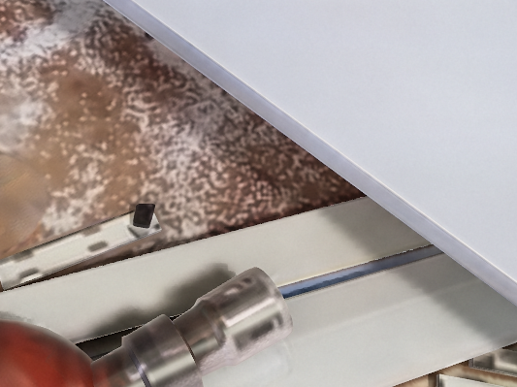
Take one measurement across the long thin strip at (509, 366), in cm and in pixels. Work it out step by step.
Real span: about 1.3 cm
Edge pixels: (508, 375), (513, 351)
Span in pixels = sqrt((513 - 508)^2 + (375 - 351)^2) = 25 px
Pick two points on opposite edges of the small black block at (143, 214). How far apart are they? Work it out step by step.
Real span: about 1.3 cm
Edge pixels: (141, 227), (146, 203)
Span in pixels = sqrt((146 - 141)^2 + (227 - 203)^2) = 25 px
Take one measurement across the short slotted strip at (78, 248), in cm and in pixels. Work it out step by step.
Real span: about 1.6 cm
Edge pixels: (72, 232), (83, 261)
Span in pixels = sqrt((83 - 72)^2 + (261 - 232)^2) = 31 px
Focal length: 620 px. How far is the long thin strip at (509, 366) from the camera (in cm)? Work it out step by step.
Depth = focal length * real span / span in pixels = 620 * 1.3 / 25 = 32.2 cm
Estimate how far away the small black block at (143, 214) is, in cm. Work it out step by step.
Depth = focal length * real span / span in pixels = 620 * 1.3 / 25 = 32.2 cm
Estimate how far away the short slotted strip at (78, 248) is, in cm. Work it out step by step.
Depth = focal length * real span / span in pixels = 620 * 1.6 / 31 = 32.0 cm
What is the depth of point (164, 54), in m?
0.382
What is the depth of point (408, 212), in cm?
27.8
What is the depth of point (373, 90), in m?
0.295
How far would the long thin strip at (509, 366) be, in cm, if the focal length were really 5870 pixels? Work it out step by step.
Depth = focal length * real span / span in pixels = 5870 * 1.3 / 25 = 305.2 cm
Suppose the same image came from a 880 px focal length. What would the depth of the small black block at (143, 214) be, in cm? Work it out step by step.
Depth = focal length * real span / span in pixels = 880 * 1.3 / 25 = 45.8 cm
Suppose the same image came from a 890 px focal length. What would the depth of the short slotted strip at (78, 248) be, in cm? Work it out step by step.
Depth = focal length * real span / span in pixels = 890 * 1.6 / 31 = 45.9 cm
